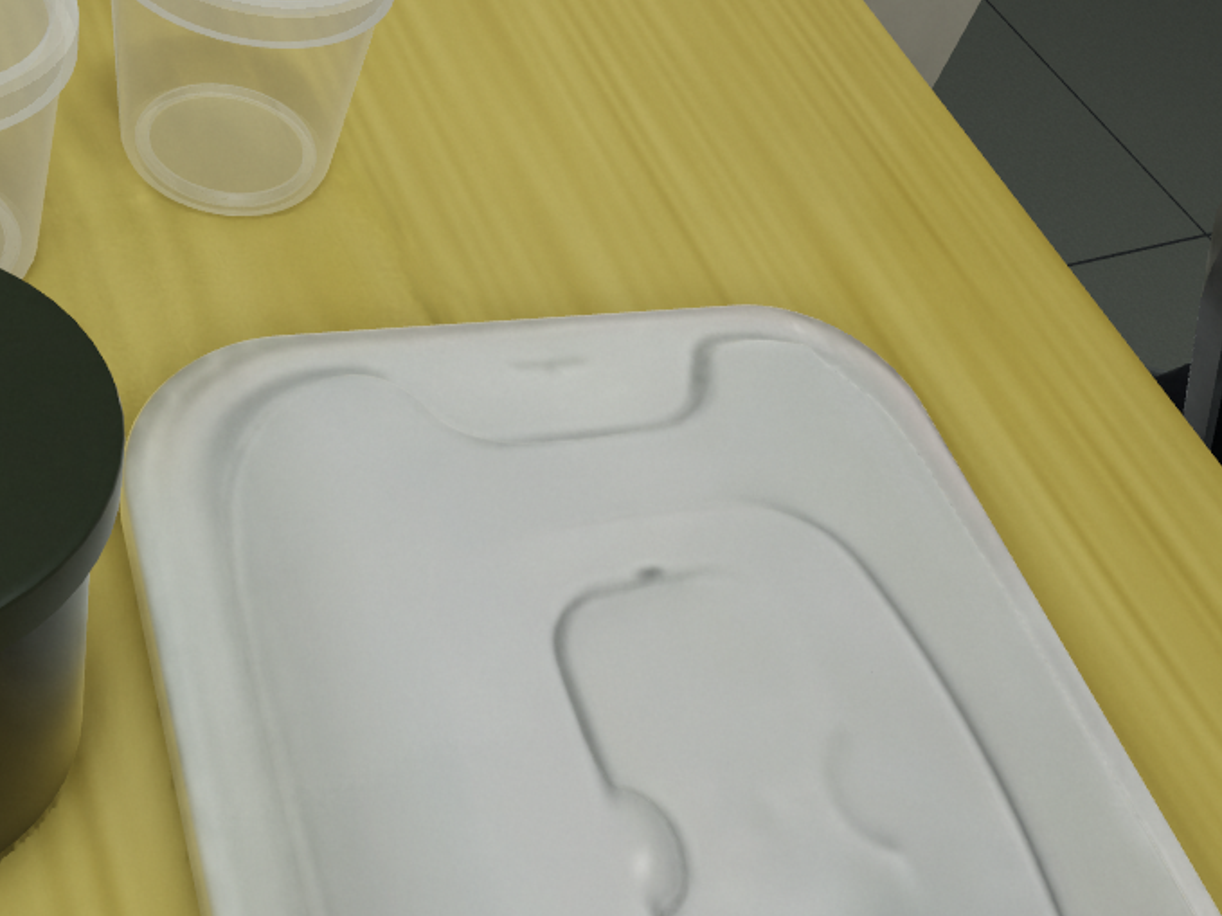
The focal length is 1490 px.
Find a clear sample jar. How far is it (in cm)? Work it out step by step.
Position in the image: (256, 58)
Edges: (113, 26), (374, 26)
Apparent size = 374 − 113 = 261 px
Actual size ≈ 5.0 cm
Distance from the camera = focal length × actual size / apparent size = 1490 × 5.0 / 261 = 28.5 cm
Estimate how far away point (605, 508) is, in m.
0.276
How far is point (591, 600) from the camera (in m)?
0.263
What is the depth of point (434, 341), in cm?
29.3
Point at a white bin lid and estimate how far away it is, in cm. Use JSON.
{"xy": [781, 803], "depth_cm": 24.7}
